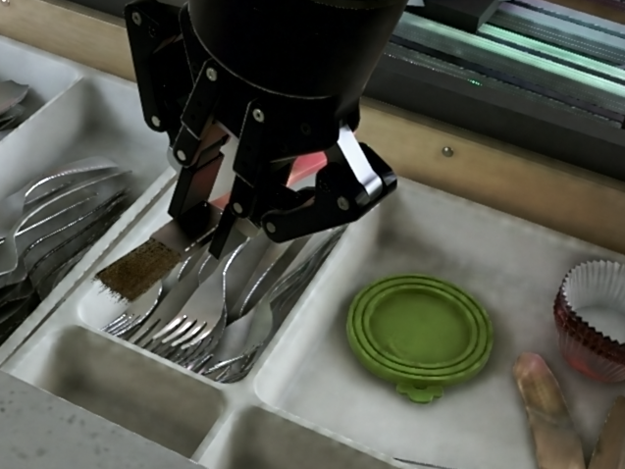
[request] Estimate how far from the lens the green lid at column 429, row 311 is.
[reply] 64.3 centimeters
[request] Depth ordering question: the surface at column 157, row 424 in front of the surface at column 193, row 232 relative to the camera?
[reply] no
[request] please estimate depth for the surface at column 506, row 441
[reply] 57.6 centimeters
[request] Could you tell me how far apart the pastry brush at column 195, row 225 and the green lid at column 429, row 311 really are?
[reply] 24.6 centimeters
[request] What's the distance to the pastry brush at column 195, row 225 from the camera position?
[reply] 44.3 centimeters
